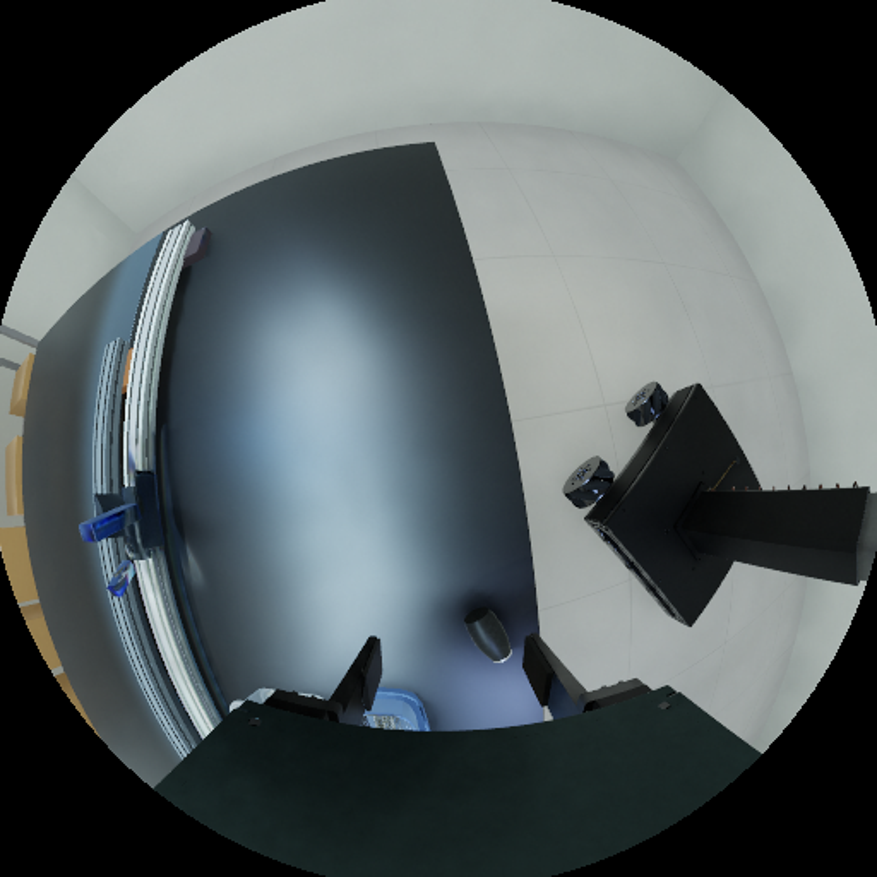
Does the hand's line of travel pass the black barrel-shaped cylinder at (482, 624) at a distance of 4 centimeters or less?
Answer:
yes
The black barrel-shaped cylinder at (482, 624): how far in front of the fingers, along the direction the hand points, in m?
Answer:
0.062 meters
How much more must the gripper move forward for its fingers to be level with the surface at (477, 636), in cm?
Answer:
6.3 centimeters
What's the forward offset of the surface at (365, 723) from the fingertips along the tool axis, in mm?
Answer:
80 millimeters
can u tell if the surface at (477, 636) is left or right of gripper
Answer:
right
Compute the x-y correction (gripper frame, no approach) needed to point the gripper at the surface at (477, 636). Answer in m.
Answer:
right: 0.021 meters and down: 0.021 meters
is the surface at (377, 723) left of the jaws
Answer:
yes
